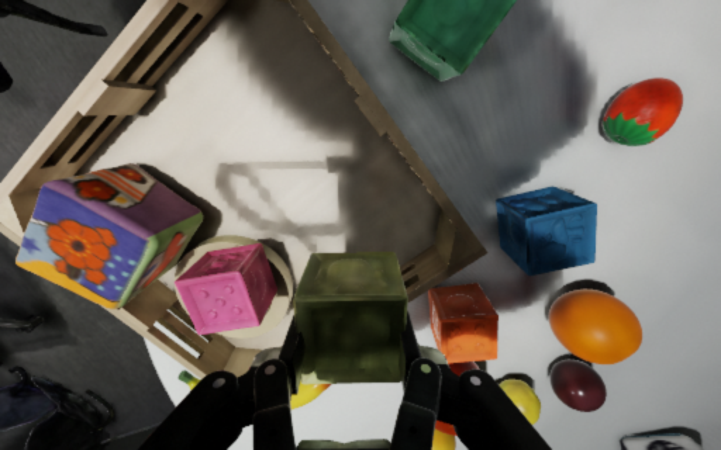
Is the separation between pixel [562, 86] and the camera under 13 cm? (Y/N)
N
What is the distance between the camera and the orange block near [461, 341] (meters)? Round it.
0.27 m
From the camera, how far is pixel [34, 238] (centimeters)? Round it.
20 cm
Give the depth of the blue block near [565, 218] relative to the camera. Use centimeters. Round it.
22 cm
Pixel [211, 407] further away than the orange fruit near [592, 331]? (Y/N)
N
